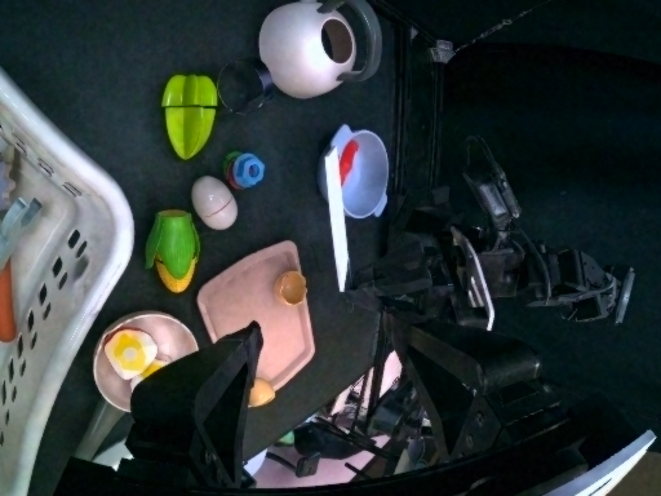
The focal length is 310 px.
### How far is the white toy cleaver at (332, 195) located from the light green toy at (189, 88)? Report lengths in inches. A rough figure will do. Digits only.
6

### How far is the white kettle at (319, 49) located from the surface at (511, 397)? Report lengths in inches. A rough figure will do. Digits only.
13

### How far is the surface at (57, 246) located from the surface at (644, 235)? Report lengths in inches. A rough figure will do. Digits only.
35

### How far is the surface at (417, 80) located from the surface at (129, 246)? Report lengths in inches. A rough figure will do. Digits only.
24

### How far is the surface at (151, 105) located from the surface at (466, 141)? Report lengths in inches. A rough figure will do. Digits only.
11

### What's the camera depth reading for the light green toy at (189, 88)? Report lengths in inches. A rough figure will do. Digits only.
9

### How far does the surface at (511, 397) lie from the point of view of this shot? Report lengths in inches. A rough figure will do. Digits only.
3

### What's the depth to the white toy cleaver at (332, 195)? Report lengths in inches. A rough figure will do. Digits only.
8

